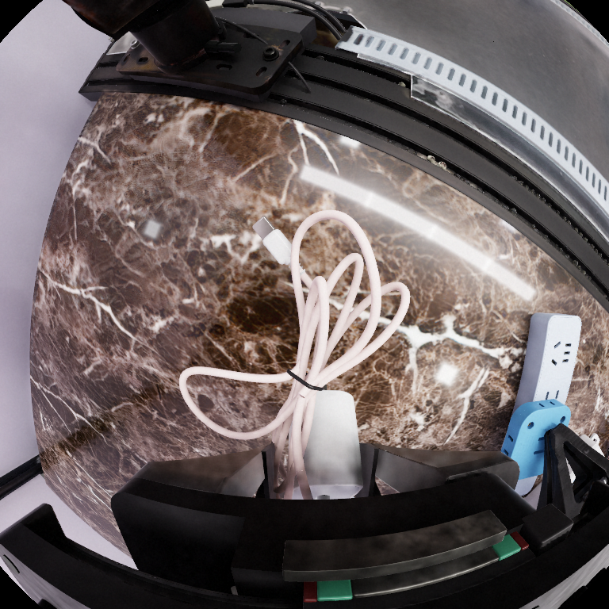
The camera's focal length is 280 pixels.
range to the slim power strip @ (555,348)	14.6 cm
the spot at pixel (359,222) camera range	18.5 cm
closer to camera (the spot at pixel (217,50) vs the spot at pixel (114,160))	the spot at pixel (217,50)
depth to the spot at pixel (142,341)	21.8 cm
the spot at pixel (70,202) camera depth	21.9 cm
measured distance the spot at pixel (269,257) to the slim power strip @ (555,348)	23.0 cm
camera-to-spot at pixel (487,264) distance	17.5 cm
